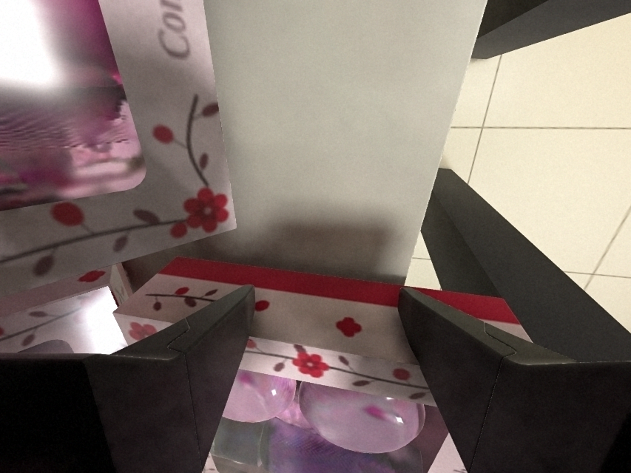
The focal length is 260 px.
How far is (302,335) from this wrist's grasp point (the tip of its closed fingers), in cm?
1.8

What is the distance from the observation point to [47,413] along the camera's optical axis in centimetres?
3.6

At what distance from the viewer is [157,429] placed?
49mm

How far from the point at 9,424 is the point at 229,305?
5.0cm

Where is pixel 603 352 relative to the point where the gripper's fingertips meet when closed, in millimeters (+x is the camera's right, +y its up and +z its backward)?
(328, -109, -203)

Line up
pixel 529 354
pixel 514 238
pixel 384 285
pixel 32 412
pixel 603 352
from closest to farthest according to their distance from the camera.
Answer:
pixel 32 412, pixel 529 354, pixel 384 285, pixel 603 352, pixel 514 238

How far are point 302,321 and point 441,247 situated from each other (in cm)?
63.8

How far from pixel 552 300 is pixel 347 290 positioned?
425 mm

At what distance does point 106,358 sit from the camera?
3.7 centimetres

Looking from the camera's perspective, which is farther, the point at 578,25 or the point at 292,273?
the point at 578,25

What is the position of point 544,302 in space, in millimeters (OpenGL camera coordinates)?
(324, -96, -384)

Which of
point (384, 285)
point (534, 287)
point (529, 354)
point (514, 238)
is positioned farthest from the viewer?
point (514, 238)

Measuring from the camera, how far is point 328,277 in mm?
133

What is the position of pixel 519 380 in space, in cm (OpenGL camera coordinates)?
(4.1, -3.0, -5.4)

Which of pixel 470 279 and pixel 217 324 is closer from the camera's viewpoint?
pixel 217 324

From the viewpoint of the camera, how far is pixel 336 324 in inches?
4.17

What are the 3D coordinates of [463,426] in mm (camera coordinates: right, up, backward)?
(39, -51, -71)

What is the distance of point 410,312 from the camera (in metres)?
0.097

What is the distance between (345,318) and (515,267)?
481mm

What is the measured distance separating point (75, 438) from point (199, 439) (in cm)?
3.5

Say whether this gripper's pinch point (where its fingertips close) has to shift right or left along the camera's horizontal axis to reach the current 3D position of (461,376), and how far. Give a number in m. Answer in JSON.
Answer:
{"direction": "right", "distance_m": 0.034}

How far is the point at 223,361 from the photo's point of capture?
0.251 ft

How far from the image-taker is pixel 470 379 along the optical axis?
0.223ft

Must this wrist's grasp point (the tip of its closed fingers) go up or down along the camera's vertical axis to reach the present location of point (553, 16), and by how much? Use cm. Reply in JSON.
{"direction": "up", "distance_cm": 39.8}

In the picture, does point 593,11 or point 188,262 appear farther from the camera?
point 593,11

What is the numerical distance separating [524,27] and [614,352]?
1.945 ft

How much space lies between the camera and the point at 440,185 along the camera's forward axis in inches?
34.34
